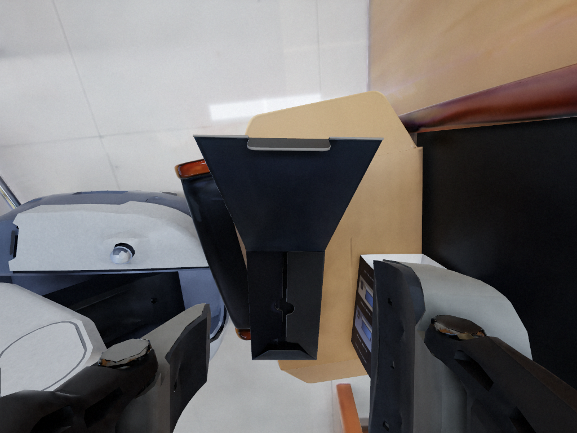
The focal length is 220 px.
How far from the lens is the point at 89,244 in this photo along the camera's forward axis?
53.6 cm

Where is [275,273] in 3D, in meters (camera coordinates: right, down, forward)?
(-0.016, 0.074, 0.288)

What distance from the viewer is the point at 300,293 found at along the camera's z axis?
0.951 feet

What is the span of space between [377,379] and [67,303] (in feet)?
2.691

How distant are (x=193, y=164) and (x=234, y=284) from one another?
0.851ft

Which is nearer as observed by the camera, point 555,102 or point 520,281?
point 555,102

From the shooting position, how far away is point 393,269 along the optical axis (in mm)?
61

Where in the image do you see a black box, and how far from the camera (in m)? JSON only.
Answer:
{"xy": [285, 213], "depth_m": 0.182}

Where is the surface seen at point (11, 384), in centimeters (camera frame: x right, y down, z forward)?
(-38.1, 23.1, 30.5)

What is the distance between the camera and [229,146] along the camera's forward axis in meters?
0.115

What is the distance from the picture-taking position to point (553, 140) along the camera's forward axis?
6.52 inches

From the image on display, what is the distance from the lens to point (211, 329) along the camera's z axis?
2.338ft

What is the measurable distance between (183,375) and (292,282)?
0.229m

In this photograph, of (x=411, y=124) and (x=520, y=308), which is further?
(x=411, y=124)

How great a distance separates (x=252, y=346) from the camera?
1.038ft

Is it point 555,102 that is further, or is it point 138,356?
point 555,102

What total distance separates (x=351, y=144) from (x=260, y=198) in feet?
0.242

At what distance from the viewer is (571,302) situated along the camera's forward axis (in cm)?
17.8
